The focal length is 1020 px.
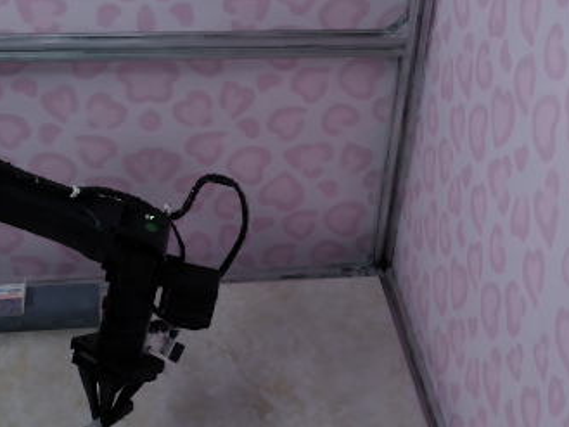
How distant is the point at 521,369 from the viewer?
1.16 meters

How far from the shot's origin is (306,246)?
5.621 ft

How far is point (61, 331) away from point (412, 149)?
598mm

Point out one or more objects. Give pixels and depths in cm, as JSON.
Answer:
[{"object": "flat gray block", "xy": [37, 310], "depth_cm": 150.8}]

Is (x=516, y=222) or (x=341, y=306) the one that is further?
(x=341, y=306)

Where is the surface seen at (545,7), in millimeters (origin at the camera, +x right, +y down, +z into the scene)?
(276, -217, 1091)

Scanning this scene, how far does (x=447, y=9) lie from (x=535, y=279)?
442 mm

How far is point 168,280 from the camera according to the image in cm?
118.6

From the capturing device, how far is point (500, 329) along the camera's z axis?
1220 millimetres

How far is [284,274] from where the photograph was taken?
1.67 meters

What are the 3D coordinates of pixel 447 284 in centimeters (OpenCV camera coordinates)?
(22.6, 9.9, 141.7)

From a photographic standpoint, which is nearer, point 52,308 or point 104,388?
point 104,388

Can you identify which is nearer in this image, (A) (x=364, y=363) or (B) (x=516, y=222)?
(B) (x=516, y=222)

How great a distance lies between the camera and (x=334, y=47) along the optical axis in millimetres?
1462

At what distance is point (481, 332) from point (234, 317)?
0.43m

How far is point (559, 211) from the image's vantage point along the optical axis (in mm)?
1060

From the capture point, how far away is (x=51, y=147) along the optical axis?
1539 mm

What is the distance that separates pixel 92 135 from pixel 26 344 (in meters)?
0.33
